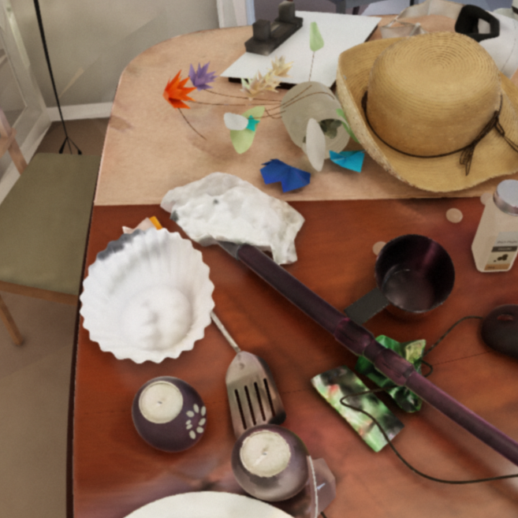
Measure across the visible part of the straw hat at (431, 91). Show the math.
Physical size: about 21.7 cm
Edge pixels: (413, 35), (463, 189)
Size in pixels = sqrt((463 - 413)^2 + (189 - 35)^2) = 162 px
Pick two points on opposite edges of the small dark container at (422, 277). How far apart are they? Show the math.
Physical size: about 7.6 cm
Edge pixels: (374, 268), (437, 307)
Size in pixels = sqrt((437 - 374)^2 + (307 - 268)^2) = 74 px
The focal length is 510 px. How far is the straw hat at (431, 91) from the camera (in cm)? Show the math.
Depth = focal length * physical size / size in pixels = 510 * 21.7 / 162 = 68.3 cm
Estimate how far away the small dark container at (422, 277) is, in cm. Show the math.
Depth = focal length * physical size / size in pixels = 510 * 7.6 / 74 = 52.4 cm
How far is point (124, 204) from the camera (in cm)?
63.9
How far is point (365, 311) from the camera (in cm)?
48.5
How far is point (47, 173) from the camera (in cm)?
118.9
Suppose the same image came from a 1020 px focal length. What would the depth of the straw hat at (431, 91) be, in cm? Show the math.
Depth = focal length * physical size / size in pixels = 1020 * 21.7 / 162 = 136.6 cm
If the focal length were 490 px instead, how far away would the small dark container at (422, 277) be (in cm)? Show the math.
Depth = focal length * physical size / size in pixels = 490 * 7.6 / 74 = 50.3 cm
